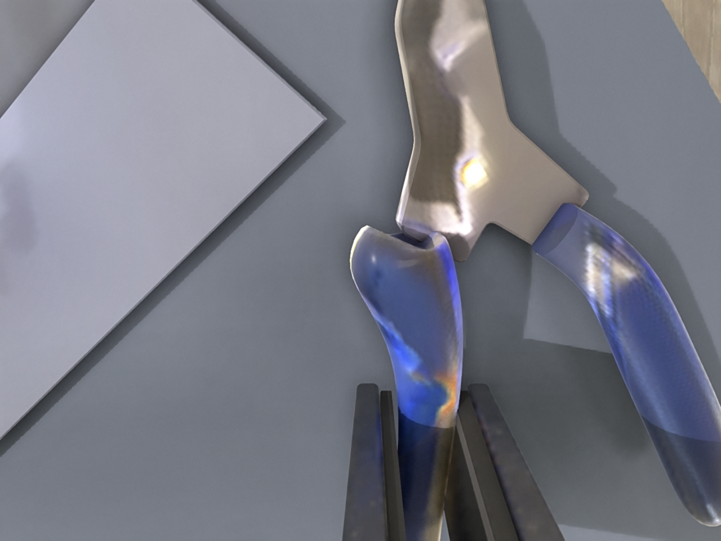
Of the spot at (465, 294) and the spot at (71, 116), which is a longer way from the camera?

the spot at (465, 294)

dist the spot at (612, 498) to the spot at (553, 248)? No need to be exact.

approximately 11 cm

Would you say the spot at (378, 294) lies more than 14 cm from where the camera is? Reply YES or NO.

NO

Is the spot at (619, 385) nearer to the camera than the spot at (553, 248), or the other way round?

the spot at (553, 248)

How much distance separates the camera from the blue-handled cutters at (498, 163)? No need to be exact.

approximately 7 cm

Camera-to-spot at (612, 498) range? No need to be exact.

approximately 14 cm

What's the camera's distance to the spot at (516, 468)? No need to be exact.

approximately 7 cm

